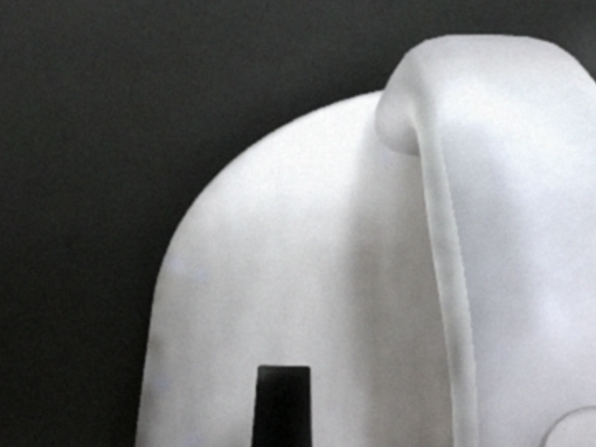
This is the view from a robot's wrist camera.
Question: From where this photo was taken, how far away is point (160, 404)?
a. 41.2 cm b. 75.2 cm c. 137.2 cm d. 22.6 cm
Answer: d.

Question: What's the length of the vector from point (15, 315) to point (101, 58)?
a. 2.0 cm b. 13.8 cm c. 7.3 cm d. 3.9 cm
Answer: c.

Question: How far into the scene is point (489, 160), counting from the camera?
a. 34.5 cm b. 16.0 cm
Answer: b.

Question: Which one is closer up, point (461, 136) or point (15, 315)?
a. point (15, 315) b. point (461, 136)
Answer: b.

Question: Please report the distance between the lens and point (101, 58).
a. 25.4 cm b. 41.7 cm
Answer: a.

